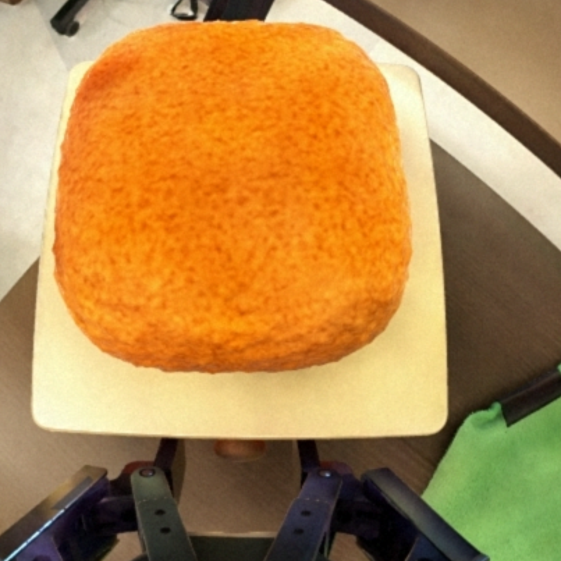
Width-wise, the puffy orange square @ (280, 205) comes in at 8.8 cm.
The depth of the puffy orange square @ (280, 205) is 11.6 cm.
